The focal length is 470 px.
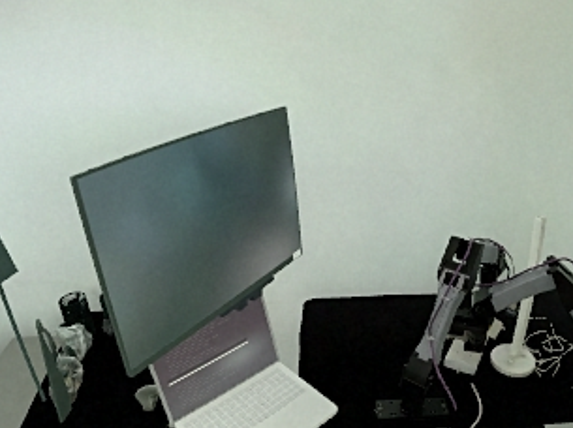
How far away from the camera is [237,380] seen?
111.6cm

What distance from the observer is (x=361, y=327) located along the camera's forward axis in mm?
1561

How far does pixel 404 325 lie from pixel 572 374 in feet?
1.97

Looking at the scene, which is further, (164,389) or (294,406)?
(294,406)

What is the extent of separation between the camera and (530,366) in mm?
1269

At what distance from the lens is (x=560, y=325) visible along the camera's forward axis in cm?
148.3

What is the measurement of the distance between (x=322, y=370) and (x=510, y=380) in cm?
58.2

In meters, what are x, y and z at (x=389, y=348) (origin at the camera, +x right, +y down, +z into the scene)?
(0.341, 0.410, 1.440)

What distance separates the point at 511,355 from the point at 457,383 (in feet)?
0.76

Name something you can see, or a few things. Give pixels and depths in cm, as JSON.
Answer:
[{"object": "white desk lamp", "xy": [521, 365], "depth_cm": 128.2}]

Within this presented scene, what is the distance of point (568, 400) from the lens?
1134 millimetres

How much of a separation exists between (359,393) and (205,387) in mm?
455

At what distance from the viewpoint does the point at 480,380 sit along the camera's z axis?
4.134 feet

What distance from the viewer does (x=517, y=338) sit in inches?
50.64

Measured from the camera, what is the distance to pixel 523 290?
1.12 m

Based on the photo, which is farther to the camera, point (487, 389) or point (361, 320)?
point (361, 320)

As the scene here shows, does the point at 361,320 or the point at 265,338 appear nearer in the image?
the point at 265,338

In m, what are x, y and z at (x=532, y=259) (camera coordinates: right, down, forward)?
(0.696, 0.096, 1.205)
